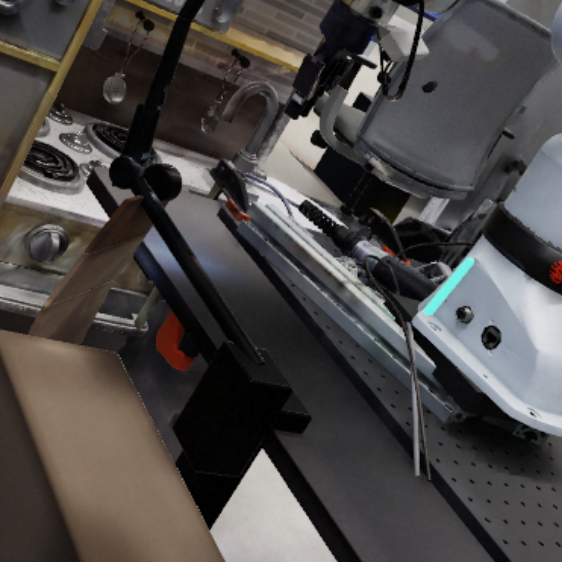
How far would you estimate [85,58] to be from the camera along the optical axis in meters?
1.75

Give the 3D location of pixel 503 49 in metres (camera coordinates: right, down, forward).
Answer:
(0.650, -0.676, 3.160)

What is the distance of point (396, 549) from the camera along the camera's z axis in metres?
0.83

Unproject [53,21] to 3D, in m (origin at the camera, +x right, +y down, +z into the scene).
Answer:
(-0.264, -0.302, 1.274)

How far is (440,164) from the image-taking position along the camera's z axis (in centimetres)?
333.9

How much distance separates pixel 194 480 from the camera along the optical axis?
1.40m

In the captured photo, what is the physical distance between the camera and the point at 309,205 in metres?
1.34

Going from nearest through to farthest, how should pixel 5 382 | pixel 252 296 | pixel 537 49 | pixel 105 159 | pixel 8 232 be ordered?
pixel 5 382 → pixel 252 296 → pixel 8 232 → pixel 105 159 → pixel 537 49

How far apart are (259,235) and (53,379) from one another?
36.7cm

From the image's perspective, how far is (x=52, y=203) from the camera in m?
1.42

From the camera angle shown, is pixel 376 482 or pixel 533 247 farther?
pixel 533 247

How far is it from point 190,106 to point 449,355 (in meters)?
0.97

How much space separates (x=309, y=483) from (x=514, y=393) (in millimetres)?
267

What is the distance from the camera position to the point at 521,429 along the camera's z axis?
1.12m

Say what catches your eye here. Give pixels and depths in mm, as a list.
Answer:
- tap spout [255,141]: 1811 mm

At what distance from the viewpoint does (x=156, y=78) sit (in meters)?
0.96

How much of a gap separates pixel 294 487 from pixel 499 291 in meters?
0.31

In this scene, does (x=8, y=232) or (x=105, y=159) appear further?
(x=105, y=159)
